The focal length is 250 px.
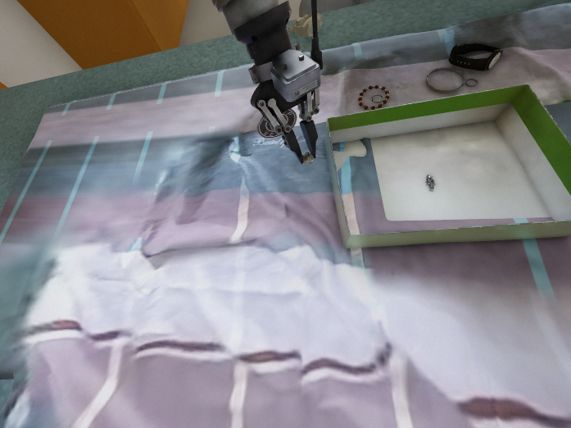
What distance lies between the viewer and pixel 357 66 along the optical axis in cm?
53.3

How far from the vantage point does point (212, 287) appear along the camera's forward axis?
1.308 ft

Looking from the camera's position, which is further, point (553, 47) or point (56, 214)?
point (553, 47)

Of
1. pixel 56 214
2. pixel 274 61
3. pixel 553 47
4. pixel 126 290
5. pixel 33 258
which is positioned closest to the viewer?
pixel 274 61

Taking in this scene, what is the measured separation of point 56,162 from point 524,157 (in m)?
0.941

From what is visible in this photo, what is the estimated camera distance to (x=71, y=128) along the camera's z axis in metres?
0.568

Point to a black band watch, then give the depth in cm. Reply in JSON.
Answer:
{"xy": [478, 66], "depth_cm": 49.1}

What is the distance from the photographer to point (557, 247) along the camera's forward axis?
0.391 metres

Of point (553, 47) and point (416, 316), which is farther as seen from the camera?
point (553, 47)

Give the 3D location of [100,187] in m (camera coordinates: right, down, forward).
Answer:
(-0.427, -0.062, 0.488)

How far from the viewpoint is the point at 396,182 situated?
43.9 centimetres

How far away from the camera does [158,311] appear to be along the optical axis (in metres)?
0.389

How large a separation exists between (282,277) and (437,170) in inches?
11.85

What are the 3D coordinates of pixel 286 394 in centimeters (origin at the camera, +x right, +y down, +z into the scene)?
(-0.8, 23.3, 35.2)

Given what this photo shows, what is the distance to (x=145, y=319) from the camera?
38.6cm

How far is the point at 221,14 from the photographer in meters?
1.473

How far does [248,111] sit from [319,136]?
0.172m

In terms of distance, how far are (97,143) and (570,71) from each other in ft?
3.100

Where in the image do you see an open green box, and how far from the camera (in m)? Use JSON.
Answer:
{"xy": [464, 158], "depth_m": 0.444}
